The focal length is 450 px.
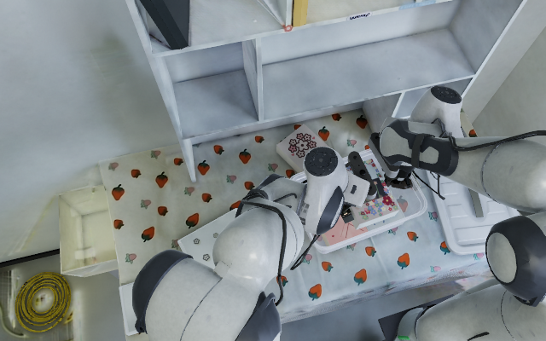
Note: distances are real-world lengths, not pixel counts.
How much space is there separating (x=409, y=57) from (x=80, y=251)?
126.5 centimetres

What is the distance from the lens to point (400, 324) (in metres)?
1.19

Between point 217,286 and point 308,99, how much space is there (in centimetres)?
68.7

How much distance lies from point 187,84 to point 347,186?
0.51 metres

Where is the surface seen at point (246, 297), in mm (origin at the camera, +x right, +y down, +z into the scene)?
(-35, 168, 591)

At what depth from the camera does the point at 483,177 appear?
0.71m

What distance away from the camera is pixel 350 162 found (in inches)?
42.30

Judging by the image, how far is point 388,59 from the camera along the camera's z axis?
4.019 feet

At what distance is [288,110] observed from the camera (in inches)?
45.33

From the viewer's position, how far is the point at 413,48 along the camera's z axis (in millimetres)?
1242

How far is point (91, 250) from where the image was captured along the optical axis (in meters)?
1.60

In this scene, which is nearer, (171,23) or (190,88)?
(171,23)

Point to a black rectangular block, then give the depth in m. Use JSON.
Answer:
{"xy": [177, 15], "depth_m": 0.801}

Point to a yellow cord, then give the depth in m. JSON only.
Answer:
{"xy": [45, 275], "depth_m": 1.966}

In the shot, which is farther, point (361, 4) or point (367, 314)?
point (367, 314)

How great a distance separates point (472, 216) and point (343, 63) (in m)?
0.61

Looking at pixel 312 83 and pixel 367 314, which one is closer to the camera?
pixel 312 83

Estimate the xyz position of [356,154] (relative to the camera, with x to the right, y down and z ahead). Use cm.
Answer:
(20.1, -3.8, 107.8)

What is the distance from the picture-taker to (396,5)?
890mm
